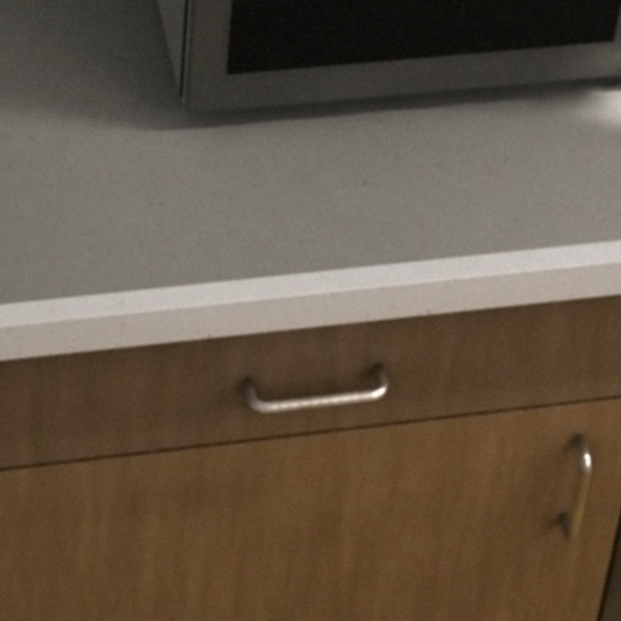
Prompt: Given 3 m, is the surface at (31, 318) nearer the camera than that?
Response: Yes.

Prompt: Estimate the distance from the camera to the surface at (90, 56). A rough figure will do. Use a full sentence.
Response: From the look of it, the surface at (90, 56) is 2.4 m from the camera.

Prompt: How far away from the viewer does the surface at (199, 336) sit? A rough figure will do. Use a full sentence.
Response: The camera depth at the surface at (199, 336) is 2.3 m.

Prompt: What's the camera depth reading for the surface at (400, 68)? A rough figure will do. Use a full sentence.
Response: Relative to the camera, the surface at (400, 68) sits at a depth of 2.3 m.

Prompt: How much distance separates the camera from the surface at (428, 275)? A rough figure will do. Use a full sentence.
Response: From the lens, the surface at (428, 275) is about 2.3 m away.

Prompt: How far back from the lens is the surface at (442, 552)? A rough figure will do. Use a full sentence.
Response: In camera coordinates, the surface at (442, 552) has a depth of 2.6 m.

